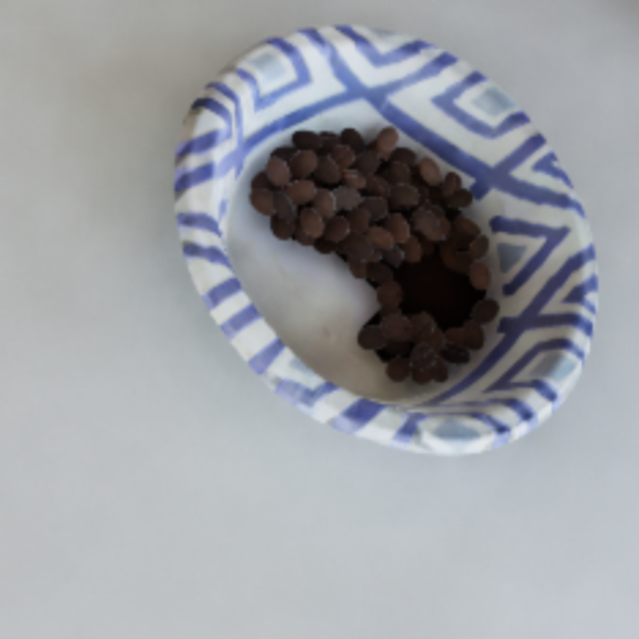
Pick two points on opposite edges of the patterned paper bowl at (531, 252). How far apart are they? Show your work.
Real size ≈ 15.1 cm
Opposite edges: (220, 71), (556, 408)
Apparent size = √((556 - 220)² + (408 - 71)²) = 476 px
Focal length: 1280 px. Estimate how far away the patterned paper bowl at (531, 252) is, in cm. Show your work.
Depth = focal length × real size / apparent size = 1280 × 15.1 / 476 = 40.6 cm
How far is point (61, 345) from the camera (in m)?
0.377
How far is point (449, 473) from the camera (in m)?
0.418
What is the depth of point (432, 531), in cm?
40.6
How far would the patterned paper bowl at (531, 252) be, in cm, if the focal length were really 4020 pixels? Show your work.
Depth = focal length × real size / apparent size = 4020 × 15.1 / 476 = 127.5 cm
